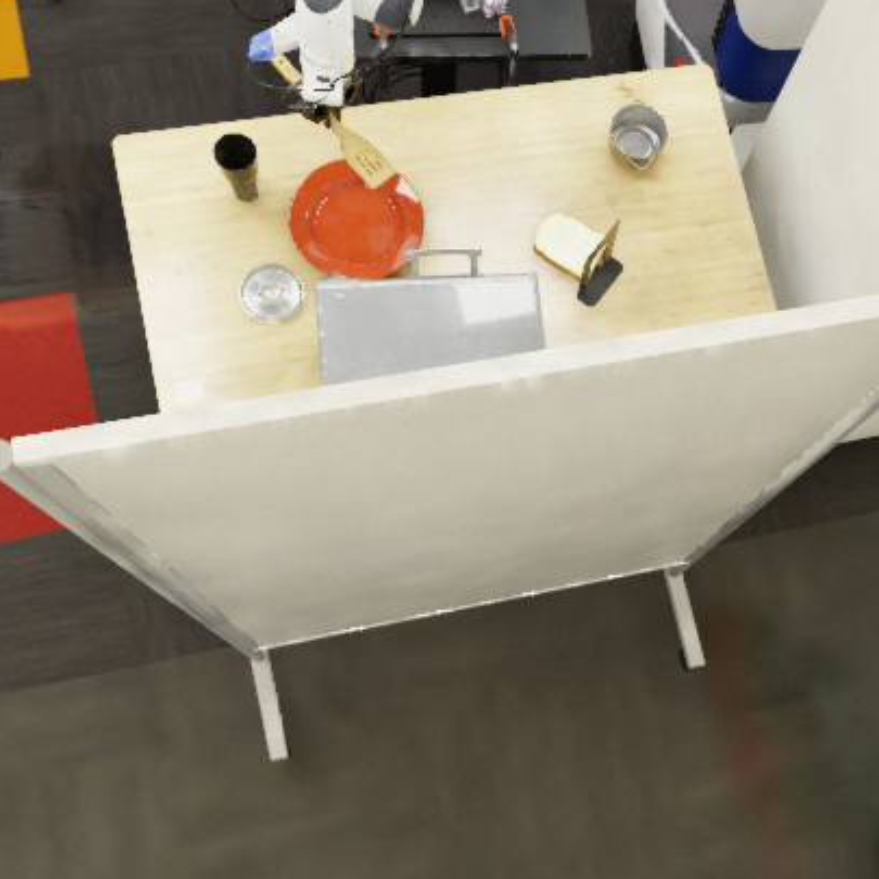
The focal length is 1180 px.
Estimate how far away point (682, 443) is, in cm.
162.0
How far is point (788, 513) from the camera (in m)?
3.17
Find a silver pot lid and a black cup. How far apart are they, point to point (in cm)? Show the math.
Silver pot lid: pixel (265, 291), depth ≈ 223.8 cm
Black cup: pixel (237, 153), depth ≈ 220.1 cm
Offset in the image plane ≈ 25.3 cm
Depth offset = 223.8 - 220.1 = 3.7 cm
Total distance = √(offset in the image plane² + depth offset²) = √(25.3² + 3.7²) = 25.6 cm
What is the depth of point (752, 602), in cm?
311.2
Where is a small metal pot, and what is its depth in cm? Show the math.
Location: (626, 142)
Edge pixels: (638, 100), (638, 169)
Size in the image = 169 - 100 = 69 px
Real size ≈ 13.7 cm
Depth = focal length · real size / size in the image = 1180 · 13.7 / 69 = 234.3 cm
